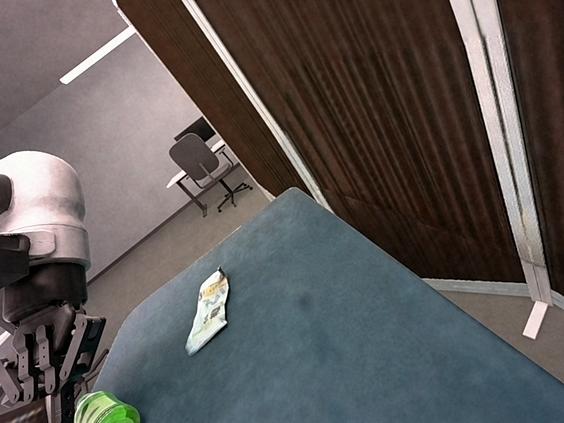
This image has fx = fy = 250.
**Of the white snack bag at x=211, y=307 and the spot at pixel x=411, y=161, which is a longer way from the camera? Reply in plain English.**
The spot at pixel x=411, y=161 is farther.

**Of the spot at pixel x=191, y=342 and the spot at pixel x=542, y=300, which is a longer way from the camera? Reply in plain English.**
The spot at pixel x=542, y=300 is farther.

**Of the spot at pixel x=28, y=173 and the spot at pixel x=445, y=42, which is a longer way from the camera? Reply in plain English.**
The spot at pixel x=445, y=42 is farther.

**Of the spot at pixel x=287, y=381 and the spot at pixel x=190, y=343, which is a longer way from the camera? Reply in plain English.**
The spot at pixel x=190, y=343 is farther.

**how far is the spot at pixel x=191, y=342 from the white snack bag at x=211, y=307 in real life
A rough figure will do. Reply in plain English.**
About 7cm apart.

**Can you estimate how far the spot at pixel x=287, y=381 is from the spot at pixel x=445, y=42? A rough figure will do. Reply in plain English.**
Looks like 66cm.

